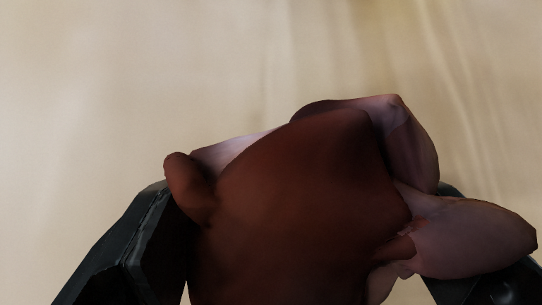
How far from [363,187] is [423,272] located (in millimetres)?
22

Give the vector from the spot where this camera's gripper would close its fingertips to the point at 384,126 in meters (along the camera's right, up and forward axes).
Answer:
(0.025, 0.017, -0.034)

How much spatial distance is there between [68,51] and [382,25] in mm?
235

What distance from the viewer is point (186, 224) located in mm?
82

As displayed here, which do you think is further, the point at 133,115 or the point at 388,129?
the point at 133,115

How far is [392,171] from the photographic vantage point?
69 mm

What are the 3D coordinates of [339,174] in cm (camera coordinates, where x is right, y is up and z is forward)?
(1.7, -0.6, 6.1)

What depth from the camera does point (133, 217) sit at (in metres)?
0.063

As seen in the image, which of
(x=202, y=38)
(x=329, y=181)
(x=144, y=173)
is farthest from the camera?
(x=202, y=38)

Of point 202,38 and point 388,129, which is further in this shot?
point 202,38

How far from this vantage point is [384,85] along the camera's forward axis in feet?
0.575

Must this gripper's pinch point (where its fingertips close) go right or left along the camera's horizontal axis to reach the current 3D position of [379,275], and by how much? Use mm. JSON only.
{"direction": "right", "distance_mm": 22}

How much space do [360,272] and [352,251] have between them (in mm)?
10

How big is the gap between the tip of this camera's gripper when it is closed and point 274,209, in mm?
43

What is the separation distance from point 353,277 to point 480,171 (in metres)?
0.149

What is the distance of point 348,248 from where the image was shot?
0.061 m

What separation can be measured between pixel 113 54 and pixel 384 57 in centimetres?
19.8

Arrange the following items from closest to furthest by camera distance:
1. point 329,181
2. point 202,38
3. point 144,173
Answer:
point 329,181
point 144,173
point 202,38

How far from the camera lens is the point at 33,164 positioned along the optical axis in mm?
154

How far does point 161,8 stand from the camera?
18.9cm

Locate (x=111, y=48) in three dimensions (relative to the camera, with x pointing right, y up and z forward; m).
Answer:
(-0.116, 0.076, 0.178)

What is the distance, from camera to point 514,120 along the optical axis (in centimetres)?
17.1

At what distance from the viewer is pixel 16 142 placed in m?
0.158

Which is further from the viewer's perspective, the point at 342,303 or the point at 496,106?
the point at 496,106

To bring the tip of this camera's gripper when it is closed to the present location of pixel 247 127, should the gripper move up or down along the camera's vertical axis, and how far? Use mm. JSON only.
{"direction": "up", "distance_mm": 26}

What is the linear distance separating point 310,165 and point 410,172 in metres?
0.025

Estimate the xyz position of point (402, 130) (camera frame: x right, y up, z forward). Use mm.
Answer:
(33, 6, 62)
